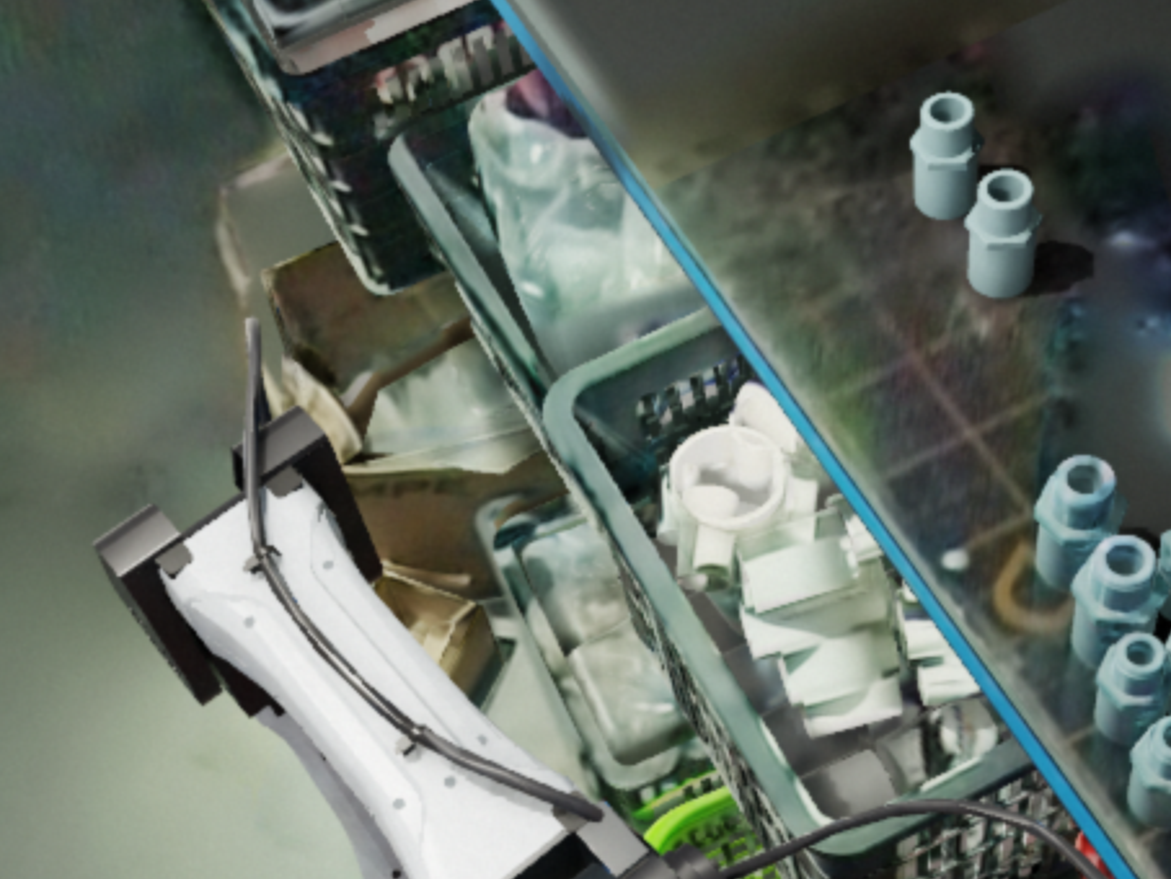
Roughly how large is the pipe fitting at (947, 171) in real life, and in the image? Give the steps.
Real span ≈ 6.4 cm
Endpoints: (947, 93), (947, 219)
Apparent span = 219 - 93 = 126 px
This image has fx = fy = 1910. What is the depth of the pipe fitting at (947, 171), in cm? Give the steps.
Distance = focal length * real span / apparent span = 1910 * 6.4 / 126 = 97.0 cm
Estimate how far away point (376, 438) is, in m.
1.87
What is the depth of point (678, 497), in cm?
112.5
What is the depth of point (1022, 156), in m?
0.97
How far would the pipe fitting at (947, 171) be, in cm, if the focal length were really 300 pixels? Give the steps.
Distance = focal length * real span / apparent span = 300 * 6.4 / 126 = 15.2 cm
